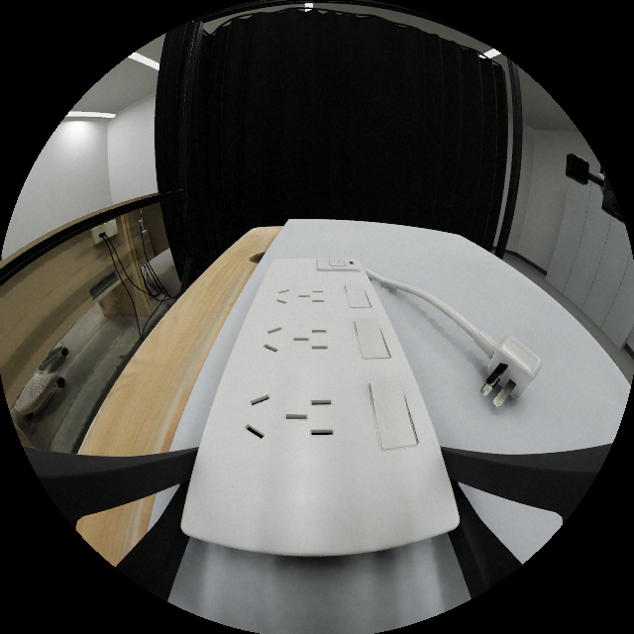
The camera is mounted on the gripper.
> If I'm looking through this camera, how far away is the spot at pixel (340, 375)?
0.091 metres.
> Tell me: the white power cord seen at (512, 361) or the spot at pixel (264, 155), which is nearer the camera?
The white power cord seen at (512, 361).
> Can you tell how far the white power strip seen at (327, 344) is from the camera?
0.108 metres.
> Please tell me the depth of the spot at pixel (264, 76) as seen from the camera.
0.741 metres.
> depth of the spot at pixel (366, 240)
0.375 metres.
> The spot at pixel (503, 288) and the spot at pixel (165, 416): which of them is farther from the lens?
The spot at pixel (503, 288).
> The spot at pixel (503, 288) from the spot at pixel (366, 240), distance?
0.247 metres.
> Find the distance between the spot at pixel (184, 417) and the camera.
0.095 metres.
